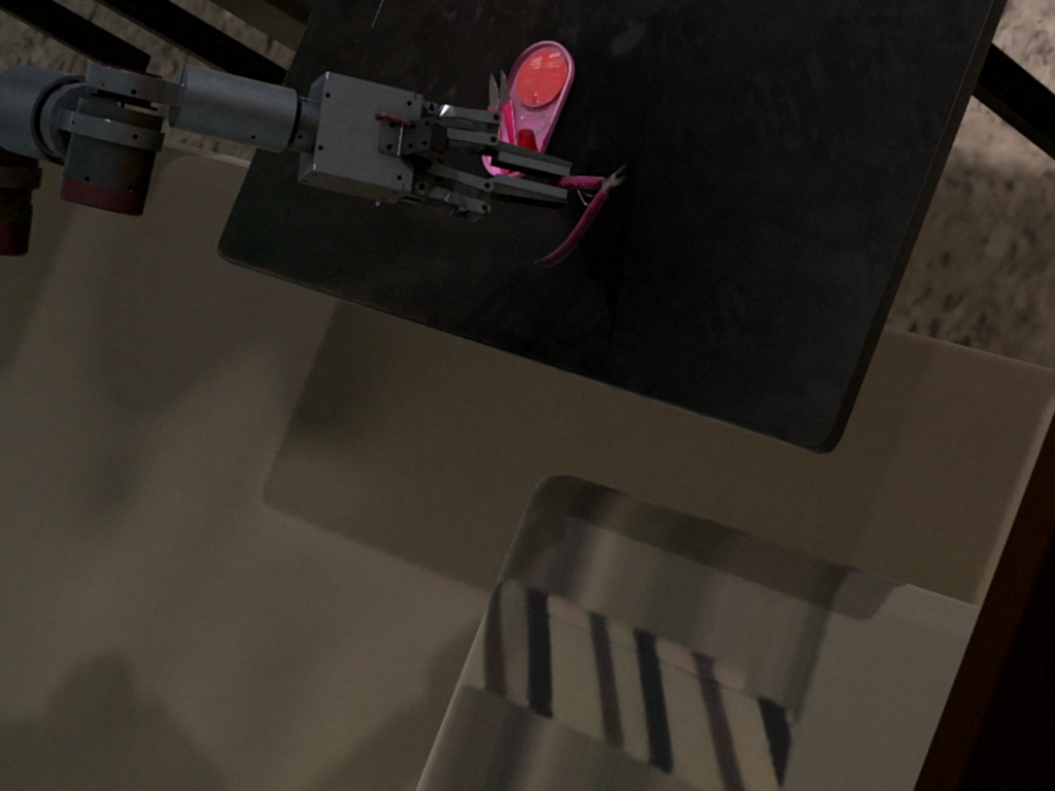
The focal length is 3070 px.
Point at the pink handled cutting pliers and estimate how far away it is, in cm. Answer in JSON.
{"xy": [565, 251], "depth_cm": 243.2}
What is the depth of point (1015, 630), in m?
2.119
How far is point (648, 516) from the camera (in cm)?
257.4
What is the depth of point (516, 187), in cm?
243.2
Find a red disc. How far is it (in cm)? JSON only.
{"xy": [548, 83], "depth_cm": 258.7}
